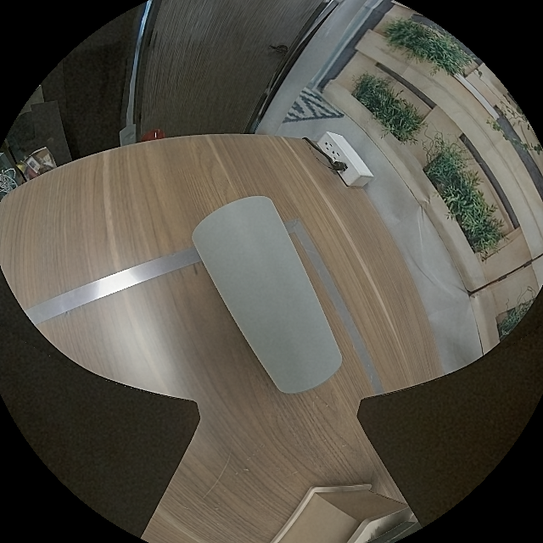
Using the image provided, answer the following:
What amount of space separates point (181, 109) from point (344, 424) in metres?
1.83

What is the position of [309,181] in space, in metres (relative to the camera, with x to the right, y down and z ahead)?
(0.071, -0.169, 0.354)

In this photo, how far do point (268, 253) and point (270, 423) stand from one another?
186mm

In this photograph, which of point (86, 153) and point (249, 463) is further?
point (86, 153)

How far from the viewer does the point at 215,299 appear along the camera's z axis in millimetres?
212

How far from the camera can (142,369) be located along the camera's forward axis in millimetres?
155

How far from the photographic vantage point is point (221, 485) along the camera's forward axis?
132mm

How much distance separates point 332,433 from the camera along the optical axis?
0.21m

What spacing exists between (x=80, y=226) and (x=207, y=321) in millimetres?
194

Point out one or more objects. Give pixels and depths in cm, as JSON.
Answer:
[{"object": "white power outlet box", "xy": [344, 151], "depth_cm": 38.1}, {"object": "grey tapered cylinder", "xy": [282, 310], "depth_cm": 15.5}]

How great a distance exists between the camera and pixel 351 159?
37.8 centimetres

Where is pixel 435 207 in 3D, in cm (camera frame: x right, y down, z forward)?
(33.8, -13.2, 31.4)

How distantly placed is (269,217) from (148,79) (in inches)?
58.84

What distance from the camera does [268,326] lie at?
15.5cm

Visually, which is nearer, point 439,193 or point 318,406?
point 318,406

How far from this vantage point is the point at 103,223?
0.18 meters

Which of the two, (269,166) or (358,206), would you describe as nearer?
(269,166)

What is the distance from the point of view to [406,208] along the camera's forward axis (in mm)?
375
